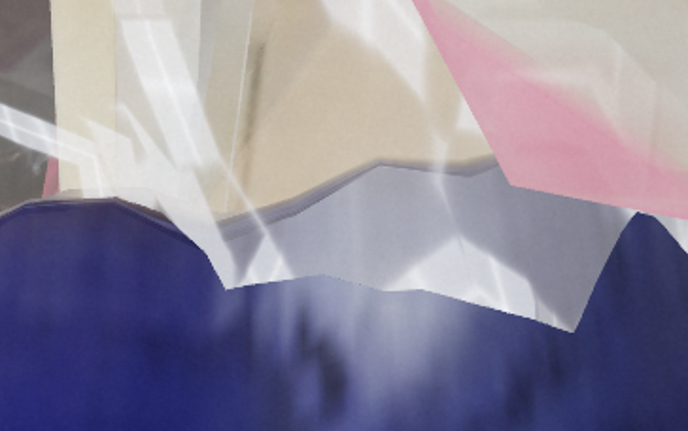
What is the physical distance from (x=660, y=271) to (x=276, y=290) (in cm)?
3.1

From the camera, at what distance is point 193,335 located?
9.7 centimetres

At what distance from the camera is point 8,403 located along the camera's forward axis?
0.095 meters

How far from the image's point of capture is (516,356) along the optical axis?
3.85 inches

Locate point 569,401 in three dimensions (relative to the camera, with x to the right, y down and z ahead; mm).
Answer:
(17, 14, 95)

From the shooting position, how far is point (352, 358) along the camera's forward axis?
9.8 centimetres

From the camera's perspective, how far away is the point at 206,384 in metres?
0.095

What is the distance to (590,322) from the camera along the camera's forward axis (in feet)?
0.322

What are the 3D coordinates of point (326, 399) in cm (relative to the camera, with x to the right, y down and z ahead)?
(-0.1, 1.4, 9.6)

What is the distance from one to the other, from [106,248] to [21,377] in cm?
1.3

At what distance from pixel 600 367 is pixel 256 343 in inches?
1.06

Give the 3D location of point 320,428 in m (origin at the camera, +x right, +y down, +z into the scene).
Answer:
(-0.002, 0.016, 0.095)

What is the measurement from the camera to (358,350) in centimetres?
9.9

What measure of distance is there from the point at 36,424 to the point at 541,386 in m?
0.039

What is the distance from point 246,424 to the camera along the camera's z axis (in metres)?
0.094

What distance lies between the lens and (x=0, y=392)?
9.5 cm
